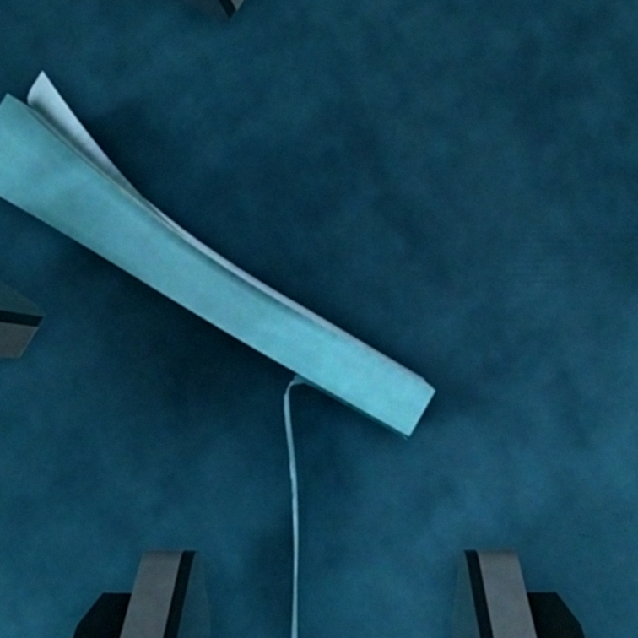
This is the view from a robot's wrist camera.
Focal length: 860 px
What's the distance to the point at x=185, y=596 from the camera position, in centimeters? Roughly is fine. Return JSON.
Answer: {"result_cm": 11}
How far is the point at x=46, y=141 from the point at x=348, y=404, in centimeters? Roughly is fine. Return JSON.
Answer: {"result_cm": 6}
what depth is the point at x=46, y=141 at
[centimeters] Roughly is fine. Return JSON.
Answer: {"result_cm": 13}
